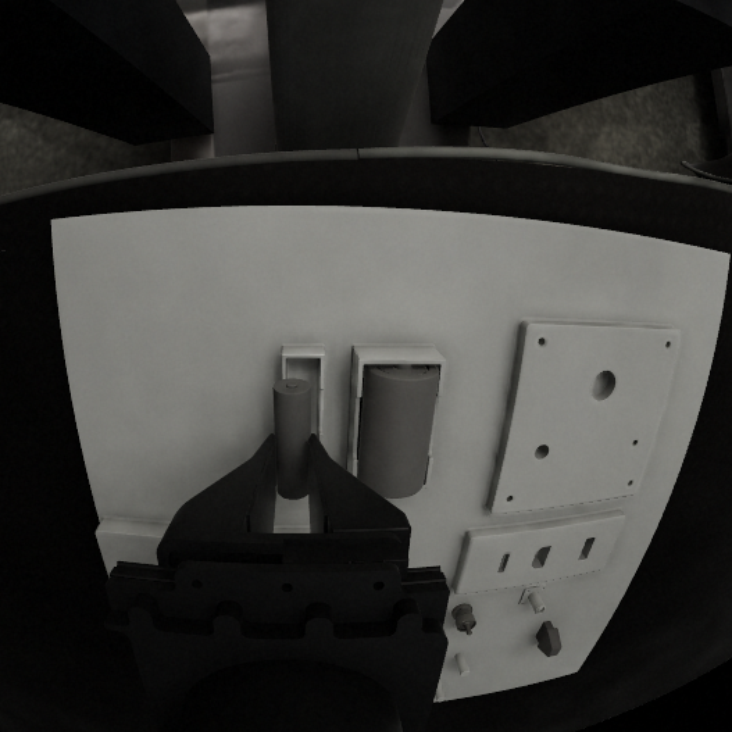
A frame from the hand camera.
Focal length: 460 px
Is the distance from the camera to pixel (196,338) greater than the distance to pixel (567,135)?
No.
Pixel (263,716) is less than 3 cm from camera, true?
No.
Work out how far pixel (100,531) is from the camera's viewpoint. In centimeters, please. No need to be exact. Digits only.
21
how far away is pixel (167,703) from the camera in this shot
In centimeters, please. No need to be exact. Digits only.
9
Between pixel (59,275) and pixel (504,566), which is further from where the shot was taken?
pixel (504,566)
